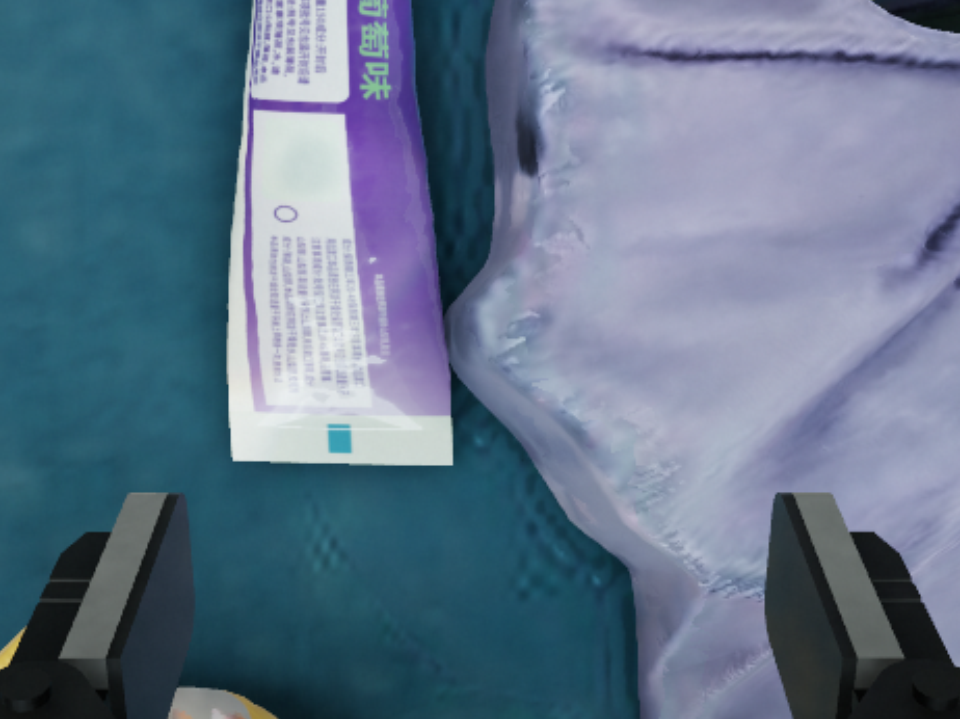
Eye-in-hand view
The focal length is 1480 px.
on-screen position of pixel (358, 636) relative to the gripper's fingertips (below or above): below
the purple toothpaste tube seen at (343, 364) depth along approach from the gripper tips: 5.0 inches
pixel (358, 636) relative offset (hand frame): left: 1.1 inches, down: 4.1 inches and forward: 4.8 inches
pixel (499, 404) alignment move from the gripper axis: right: 0.2 inches and down: 1.7 inches
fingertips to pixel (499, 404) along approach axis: 4.9 inches
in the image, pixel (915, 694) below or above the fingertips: below
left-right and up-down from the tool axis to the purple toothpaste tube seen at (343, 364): left: 1.2 inches and down: 1.4 inches
